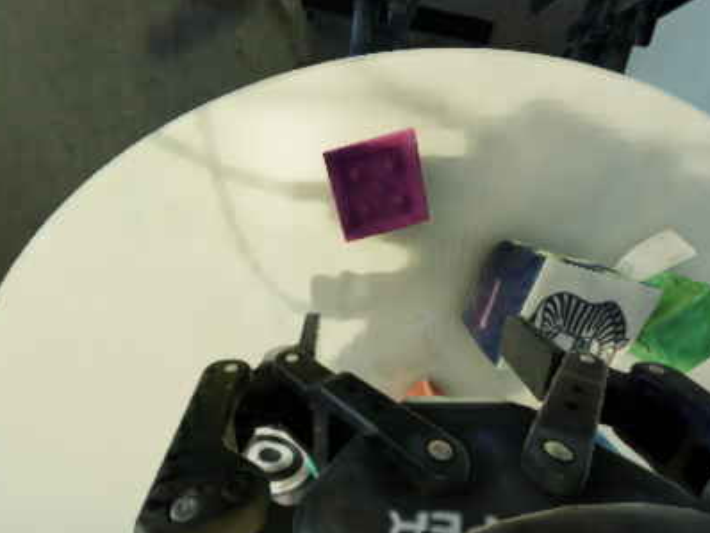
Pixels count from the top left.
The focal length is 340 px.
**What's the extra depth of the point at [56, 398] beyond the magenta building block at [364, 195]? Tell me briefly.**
The point at [56, 398] is 7.6 centimeters farther back.

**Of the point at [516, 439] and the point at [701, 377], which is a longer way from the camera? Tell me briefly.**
Probably the point at [701, 377].

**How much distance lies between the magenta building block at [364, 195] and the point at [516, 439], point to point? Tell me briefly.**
About 16.1 centimeters, straight-line.

